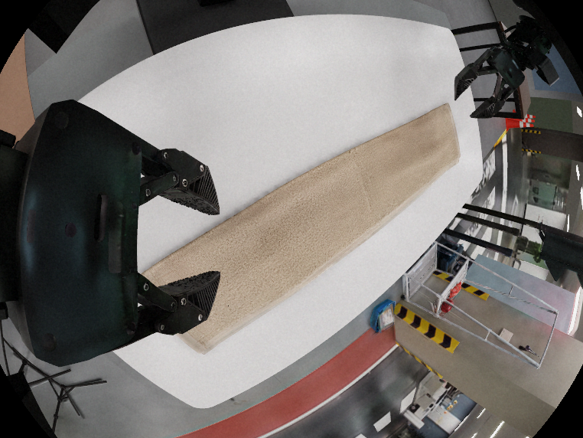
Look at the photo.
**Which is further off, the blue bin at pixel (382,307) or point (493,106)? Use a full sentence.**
Between point (493,106) and the blue bin at pixel (382,307), the one that lies farther from the camera is the blue bin at pixel (382,307).

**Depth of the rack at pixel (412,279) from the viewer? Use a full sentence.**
The camera is separated from the rack at pixel (412,279) by 1728 mm.

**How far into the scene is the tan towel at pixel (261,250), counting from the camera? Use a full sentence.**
From the viewpoint of this photo, the tan towel at pixel (261,250) is 312 mm away.

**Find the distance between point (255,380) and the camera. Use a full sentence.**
The scene depth at point (255,380) is 382 mm.

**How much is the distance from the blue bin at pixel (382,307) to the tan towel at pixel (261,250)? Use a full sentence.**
Going straight from the blue bin at pixel (382,307) to the tan towel at pixel (261,250) covers 1858 mm.

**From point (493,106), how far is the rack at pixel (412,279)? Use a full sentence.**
Point (493,106) and the rack at pixel (412,279) sit about 1755 mm from each other.

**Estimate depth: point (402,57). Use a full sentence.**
Seen from the camera, point (402,57) lies at a depth of 358 mm.

